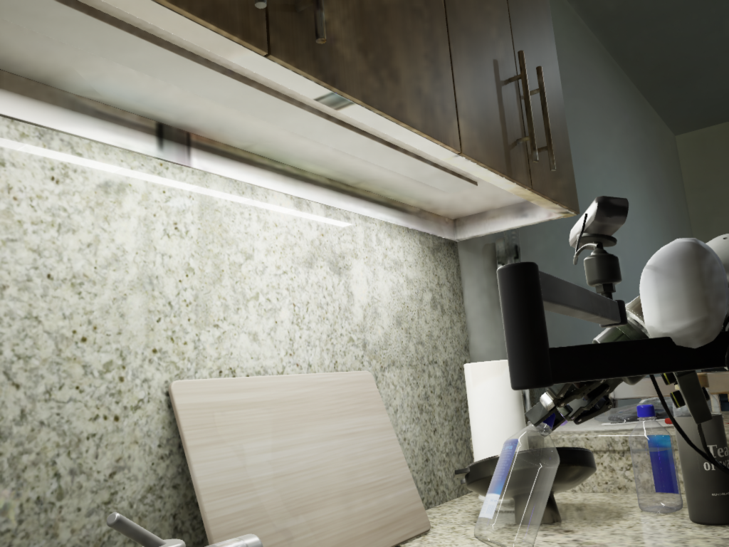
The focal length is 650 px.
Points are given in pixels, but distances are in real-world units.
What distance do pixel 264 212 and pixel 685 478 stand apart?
79.8 centimetres

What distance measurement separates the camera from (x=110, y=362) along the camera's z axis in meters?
0.81

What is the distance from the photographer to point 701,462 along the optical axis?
1007mm

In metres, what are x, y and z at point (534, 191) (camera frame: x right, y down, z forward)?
(0.327, -0.157, 1.254)

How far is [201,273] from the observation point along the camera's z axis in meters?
0.95

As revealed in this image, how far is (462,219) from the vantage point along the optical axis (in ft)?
5.30

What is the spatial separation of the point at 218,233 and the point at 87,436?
13.91 inches

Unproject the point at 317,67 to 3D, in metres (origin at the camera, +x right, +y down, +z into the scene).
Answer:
(-0.053, -0.233, 0.736)

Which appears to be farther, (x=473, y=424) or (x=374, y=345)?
(x=473, y=424)

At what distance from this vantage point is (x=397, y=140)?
42.51 inches

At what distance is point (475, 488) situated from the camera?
1.15 meters

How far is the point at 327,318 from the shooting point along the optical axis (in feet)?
3.83

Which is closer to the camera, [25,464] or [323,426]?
[25,464]

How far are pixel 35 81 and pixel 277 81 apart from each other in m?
0.31

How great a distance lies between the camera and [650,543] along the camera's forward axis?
0.93 m

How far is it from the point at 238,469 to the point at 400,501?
1.120 feet

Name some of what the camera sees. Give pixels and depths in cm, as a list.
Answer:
- cabinet door [490, 70]: 116.7 cm
- water bottle [522, 501]: 76.5 cm

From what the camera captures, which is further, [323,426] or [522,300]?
[323,426]
